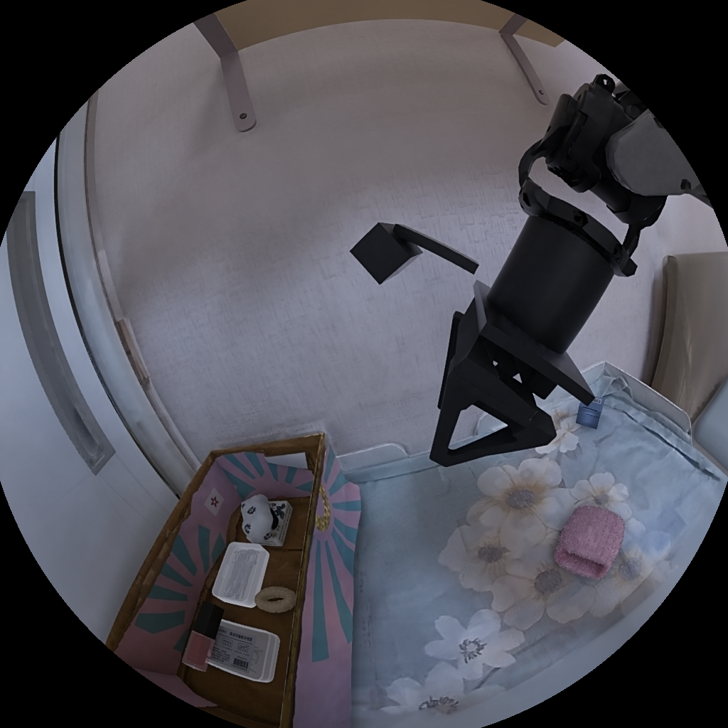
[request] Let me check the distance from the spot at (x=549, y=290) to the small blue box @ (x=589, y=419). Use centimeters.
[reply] 31.7 centimeters
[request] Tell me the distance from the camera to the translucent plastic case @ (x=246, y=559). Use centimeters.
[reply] 22.1 centimeters
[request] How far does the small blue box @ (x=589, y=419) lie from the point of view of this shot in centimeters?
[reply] 27.3 centimeters
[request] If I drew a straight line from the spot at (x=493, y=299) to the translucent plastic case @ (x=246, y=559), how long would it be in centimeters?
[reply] 34.0 centimeters
